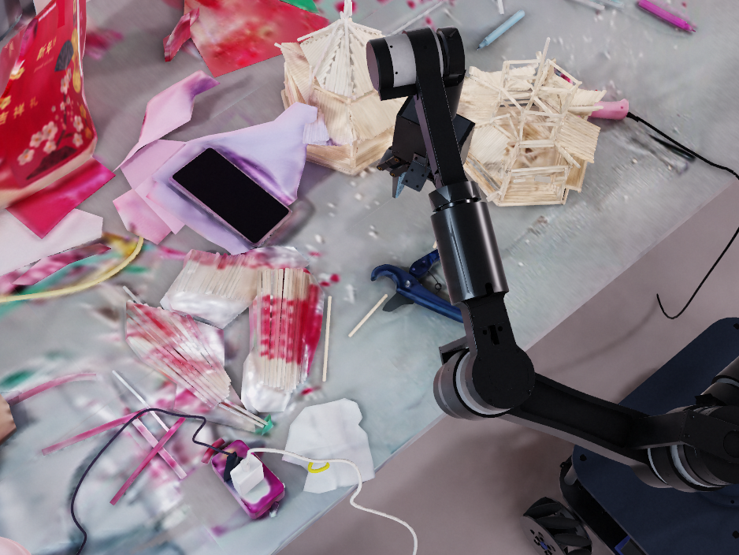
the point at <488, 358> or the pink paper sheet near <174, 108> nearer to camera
the point at <488, 358>
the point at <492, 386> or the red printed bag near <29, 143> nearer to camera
the point at <492, 386>
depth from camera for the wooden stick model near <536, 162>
~194 cm
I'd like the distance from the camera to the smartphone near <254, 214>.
~186 cm
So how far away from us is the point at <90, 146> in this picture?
~191 cm
